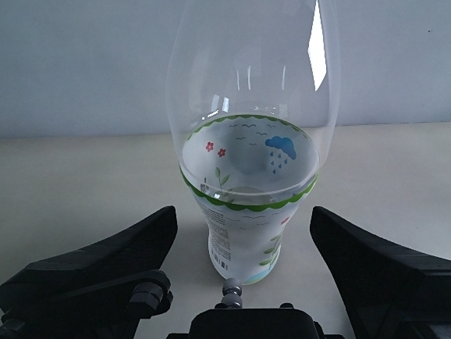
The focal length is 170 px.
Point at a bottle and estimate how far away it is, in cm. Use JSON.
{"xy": [232, 86], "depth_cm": 3.9}
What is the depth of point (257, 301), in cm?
15.6
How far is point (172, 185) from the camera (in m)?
0.25
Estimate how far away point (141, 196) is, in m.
0.23
